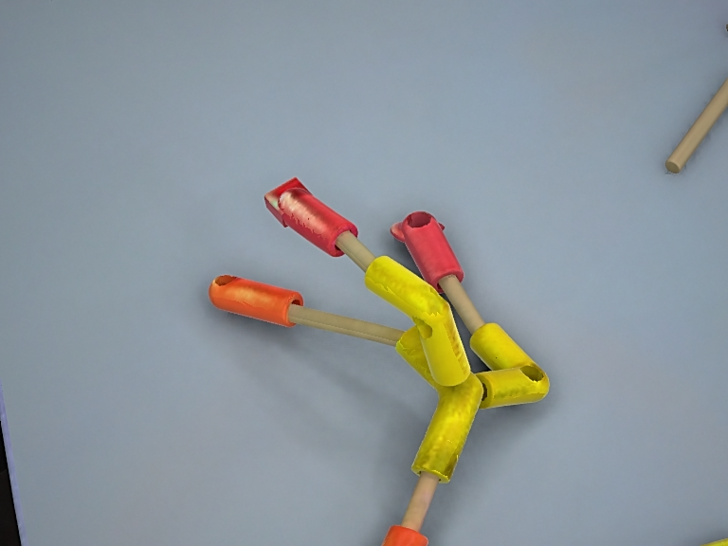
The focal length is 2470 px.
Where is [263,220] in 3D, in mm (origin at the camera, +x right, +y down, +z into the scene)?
(-27, -14, 670)

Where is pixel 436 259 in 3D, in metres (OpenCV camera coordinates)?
(0.019, -0.004, 0.647)

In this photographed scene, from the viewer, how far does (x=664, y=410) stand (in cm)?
62.6

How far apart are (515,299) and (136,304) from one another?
0.328 feet

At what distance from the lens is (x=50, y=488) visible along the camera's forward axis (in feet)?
2.027

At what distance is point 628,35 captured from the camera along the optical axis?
70.9cm

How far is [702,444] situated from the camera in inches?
24.38

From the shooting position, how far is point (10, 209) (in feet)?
2.217

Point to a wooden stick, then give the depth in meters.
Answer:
(704, 127), 0.680 meters

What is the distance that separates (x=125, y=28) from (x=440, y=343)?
0.182 metres

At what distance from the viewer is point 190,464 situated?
0.621 metres

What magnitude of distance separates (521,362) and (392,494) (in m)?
0.047

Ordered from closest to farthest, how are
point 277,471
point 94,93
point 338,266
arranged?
1. point 277,471
2. point 338,266
3. point 94,93

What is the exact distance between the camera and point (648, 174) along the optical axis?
67.6 cm

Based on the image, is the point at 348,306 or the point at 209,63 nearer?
the point at 348,306

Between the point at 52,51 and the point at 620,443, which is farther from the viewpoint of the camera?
the point at 52,51

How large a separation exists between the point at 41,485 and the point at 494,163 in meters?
0.156

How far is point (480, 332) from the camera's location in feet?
2.072
